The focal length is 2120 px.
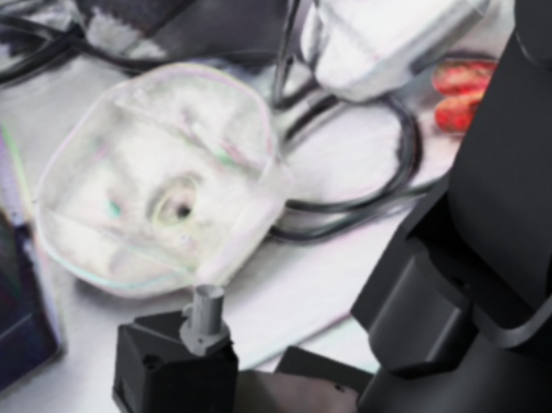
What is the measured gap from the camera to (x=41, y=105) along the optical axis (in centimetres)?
104.3

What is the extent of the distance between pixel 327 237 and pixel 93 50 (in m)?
0.222

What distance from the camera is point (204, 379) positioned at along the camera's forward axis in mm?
532

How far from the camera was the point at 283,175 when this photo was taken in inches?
34.11

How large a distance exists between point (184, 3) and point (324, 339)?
292 millimetres

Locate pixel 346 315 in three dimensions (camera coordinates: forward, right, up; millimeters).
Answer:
(828, 27, -43)

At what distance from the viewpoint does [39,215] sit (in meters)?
0.905

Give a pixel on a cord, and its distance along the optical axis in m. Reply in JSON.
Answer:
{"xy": [379, 197], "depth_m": 0.870}

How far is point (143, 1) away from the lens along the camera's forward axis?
1.045m

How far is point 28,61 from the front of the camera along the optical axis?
1.044m

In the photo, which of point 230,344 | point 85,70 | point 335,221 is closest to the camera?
point 230,344

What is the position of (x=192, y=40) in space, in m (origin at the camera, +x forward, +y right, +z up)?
(1.037, -0.041, 0.081)

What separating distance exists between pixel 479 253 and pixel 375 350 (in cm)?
4.1

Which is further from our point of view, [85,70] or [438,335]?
[85,70]

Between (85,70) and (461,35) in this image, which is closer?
(461,35)

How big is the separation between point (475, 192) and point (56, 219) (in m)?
0.370

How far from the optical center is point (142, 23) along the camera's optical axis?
41.28 inches

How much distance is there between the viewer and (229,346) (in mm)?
536
